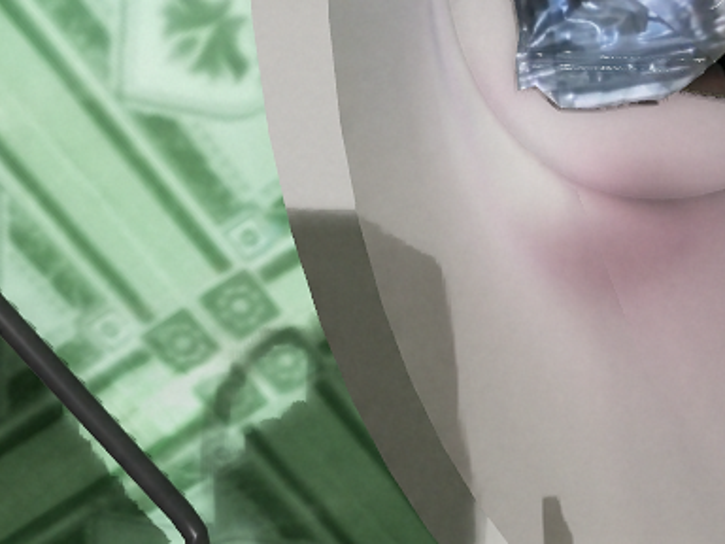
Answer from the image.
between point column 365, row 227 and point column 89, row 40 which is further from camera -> point column 89, row 40
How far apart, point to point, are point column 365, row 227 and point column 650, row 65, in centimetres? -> 32.0 centimeters
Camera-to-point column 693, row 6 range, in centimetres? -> 37.0 centimeters
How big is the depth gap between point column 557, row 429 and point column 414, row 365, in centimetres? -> 6.7 centimeters
